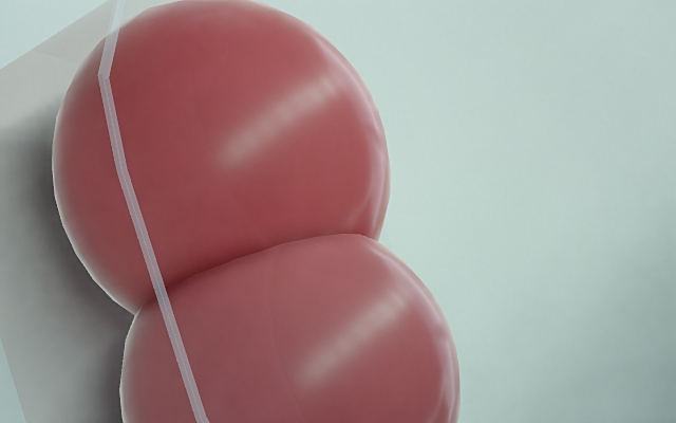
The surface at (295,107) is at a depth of 51.5 centimetres.
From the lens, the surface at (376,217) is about 53.4 centimetres away.
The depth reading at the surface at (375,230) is 53.5 centimetres.
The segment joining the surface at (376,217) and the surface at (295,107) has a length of 3.4 centimetres.
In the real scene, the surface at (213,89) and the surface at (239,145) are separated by 1.3 centimetres, point to point.
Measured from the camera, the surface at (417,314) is 51.4 centimetres away.
